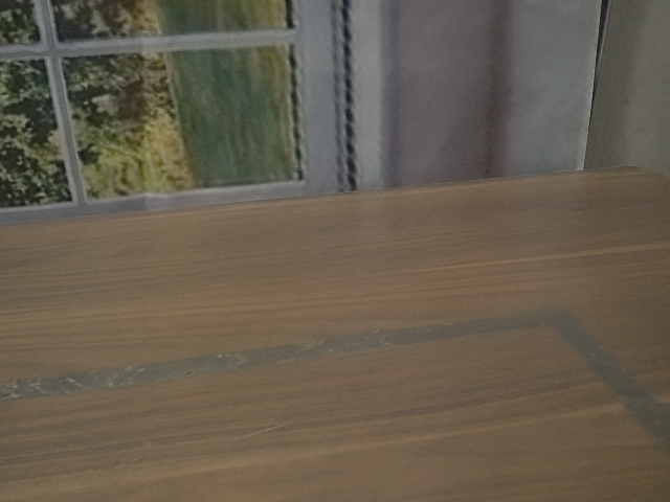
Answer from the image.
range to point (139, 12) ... 56.5 centimeters.
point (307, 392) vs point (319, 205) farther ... Point (319, 205).
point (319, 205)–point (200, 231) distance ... 11.3 centimeters.
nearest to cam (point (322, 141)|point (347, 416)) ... Point (347, 416).
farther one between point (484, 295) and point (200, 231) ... Point (200, 231).
